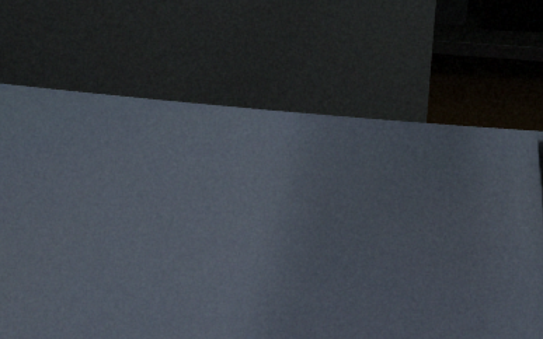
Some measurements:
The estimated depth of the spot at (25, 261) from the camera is 11.3 inches.
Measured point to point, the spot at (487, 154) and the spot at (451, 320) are 3.0 inches apart.
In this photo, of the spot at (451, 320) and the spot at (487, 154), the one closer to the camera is the spot at (451, 320).
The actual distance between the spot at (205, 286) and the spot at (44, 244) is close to 2.0 inches.
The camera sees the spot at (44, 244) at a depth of 11.6 inches.
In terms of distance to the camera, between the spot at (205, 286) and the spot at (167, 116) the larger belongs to the spot at (167, 116).
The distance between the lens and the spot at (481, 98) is 70.8 inches.
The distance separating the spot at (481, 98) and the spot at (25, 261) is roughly 62.0 inches.
